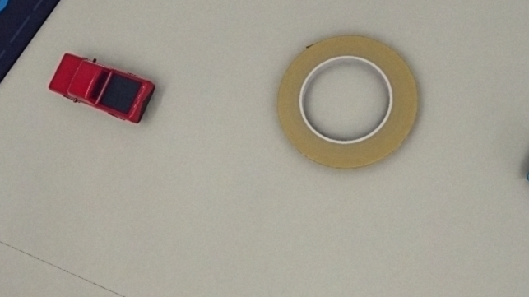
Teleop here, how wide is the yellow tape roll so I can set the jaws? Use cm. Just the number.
11.6
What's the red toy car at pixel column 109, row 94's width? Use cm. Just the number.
4.2
